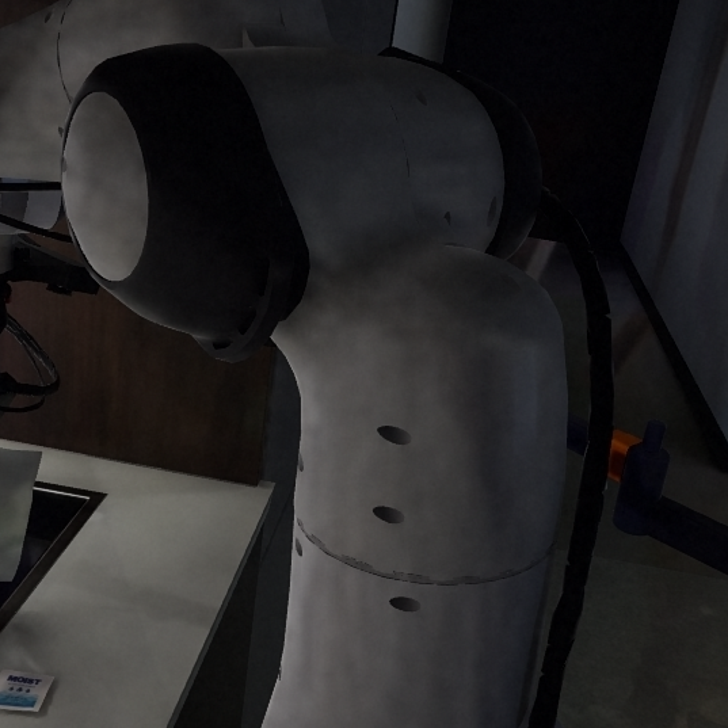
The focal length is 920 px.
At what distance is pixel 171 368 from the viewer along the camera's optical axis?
125.3cm

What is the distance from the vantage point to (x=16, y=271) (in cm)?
80.6

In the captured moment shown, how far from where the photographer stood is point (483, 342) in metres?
0.317

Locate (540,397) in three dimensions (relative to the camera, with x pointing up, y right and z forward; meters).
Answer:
(-0.012, 0.064, 0.331)

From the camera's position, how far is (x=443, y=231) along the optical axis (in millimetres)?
368

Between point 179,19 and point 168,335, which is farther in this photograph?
point 168,335

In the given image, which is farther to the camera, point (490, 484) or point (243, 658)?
point (243, 658)

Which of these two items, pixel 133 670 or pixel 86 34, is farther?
pixel 133 670

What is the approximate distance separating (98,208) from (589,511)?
21.4 centimetres

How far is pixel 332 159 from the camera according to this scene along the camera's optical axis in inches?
13.34

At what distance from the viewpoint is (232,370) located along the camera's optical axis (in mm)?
1243

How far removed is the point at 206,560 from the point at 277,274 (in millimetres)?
866

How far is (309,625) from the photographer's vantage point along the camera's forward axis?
0.366m

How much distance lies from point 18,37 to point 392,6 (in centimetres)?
153.8

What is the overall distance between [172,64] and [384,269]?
4.03 inches

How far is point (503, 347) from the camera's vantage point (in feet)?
1.048

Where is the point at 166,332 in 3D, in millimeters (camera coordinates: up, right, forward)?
(41, -261, 1236)
